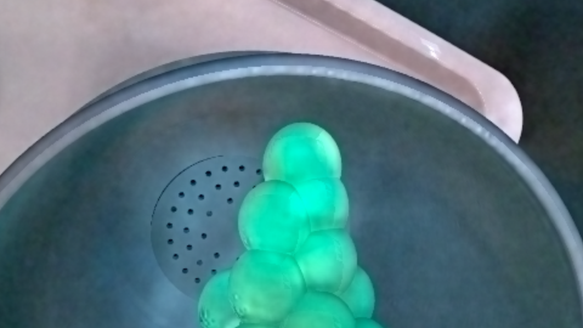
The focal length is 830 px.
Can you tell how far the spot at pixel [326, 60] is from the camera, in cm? 13.4 cm.
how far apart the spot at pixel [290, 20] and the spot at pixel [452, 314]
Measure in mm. 95 mm.
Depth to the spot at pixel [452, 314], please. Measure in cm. 21.2 cm.
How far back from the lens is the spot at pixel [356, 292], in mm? 146 mm.
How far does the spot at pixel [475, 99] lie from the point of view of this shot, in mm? 248 mm.
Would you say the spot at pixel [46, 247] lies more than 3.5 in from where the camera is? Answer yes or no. Yes.
